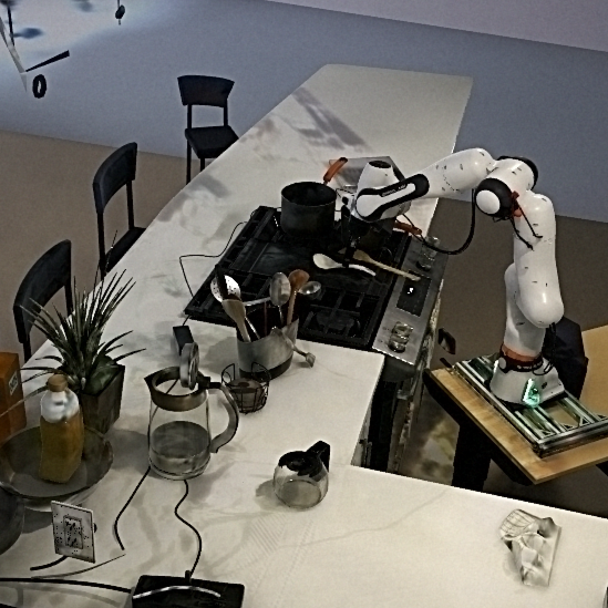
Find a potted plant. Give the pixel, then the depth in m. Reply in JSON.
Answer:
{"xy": [89, 377], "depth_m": 2.262}

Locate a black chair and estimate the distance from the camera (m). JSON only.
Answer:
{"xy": [205, 144], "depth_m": 4.699}

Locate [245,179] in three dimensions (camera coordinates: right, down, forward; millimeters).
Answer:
(-226, -478, 3743)

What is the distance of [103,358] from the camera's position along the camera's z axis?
233.5 cm

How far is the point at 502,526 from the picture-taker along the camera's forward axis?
216.0 cm

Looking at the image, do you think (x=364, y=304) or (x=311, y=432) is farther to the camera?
(x=364, y=304)

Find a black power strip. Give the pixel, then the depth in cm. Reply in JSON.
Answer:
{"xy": [163, 600], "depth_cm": 188.2}

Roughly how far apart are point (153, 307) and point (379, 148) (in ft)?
5.138

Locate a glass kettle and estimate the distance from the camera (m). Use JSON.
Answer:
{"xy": [175, 447], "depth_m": 2.193}

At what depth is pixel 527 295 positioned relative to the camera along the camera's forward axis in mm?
2644

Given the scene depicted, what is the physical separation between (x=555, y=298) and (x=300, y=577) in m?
1.093

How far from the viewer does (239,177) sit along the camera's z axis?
375.8 centimetres

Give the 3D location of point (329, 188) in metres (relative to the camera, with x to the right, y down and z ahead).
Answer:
(0.087, -0.394, 3.325)

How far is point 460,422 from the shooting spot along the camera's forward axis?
9.649 ft

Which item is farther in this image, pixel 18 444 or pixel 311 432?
pixel 311 432

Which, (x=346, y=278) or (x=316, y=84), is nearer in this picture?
(x=346, y=278)

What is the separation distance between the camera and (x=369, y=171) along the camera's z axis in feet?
9.437

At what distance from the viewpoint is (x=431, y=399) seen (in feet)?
13.550

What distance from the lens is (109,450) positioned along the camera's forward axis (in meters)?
2.160

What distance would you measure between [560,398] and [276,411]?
92.6cm

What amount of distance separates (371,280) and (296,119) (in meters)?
1.515
